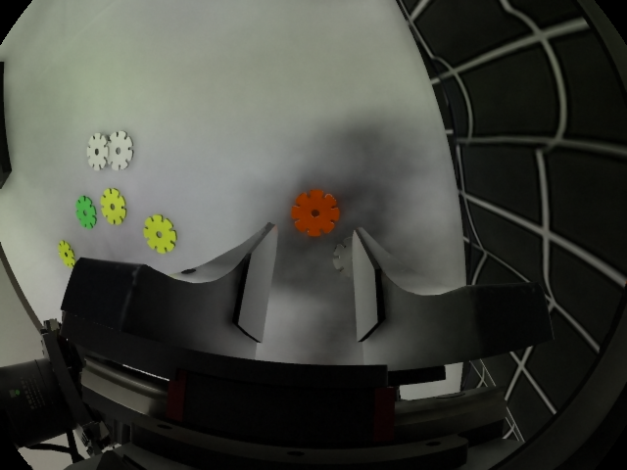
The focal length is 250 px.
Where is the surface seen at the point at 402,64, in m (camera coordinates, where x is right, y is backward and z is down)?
(0.059, -0.134, -0.114)

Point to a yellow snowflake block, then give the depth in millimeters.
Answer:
(114, 216), 166 millimeters

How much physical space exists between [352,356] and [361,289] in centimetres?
13.5

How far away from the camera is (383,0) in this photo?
0.116 meters

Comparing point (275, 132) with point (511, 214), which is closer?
point (511, 214)

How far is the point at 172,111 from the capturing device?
14.3cm

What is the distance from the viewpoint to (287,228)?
174mm

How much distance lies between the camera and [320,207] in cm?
16.6

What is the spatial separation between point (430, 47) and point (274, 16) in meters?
0.107

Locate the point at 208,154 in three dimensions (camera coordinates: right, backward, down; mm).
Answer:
(-71, -155, -55)

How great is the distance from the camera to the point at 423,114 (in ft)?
0.479

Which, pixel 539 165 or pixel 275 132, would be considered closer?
pixel 539 165

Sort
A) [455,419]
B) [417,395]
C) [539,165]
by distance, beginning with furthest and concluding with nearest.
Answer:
[417,395] > [539,165] > [455,419]

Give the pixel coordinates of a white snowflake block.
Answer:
[123,162]

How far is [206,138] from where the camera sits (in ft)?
0.497

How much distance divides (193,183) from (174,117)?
0.051 metres

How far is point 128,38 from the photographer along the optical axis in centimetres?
11.8

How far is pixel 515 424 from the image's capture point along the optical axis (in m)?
0.107

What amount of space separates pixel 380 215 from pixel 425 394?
0.799 ft

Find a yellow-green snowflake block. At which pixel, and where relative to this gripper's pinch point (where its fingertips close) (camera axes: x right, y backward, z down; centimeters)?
(158, 226), offset (-12.0, -2.7, 0.0)

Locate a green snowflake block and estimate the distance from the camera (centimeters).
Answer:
[89, 218], 16.6 centimeters
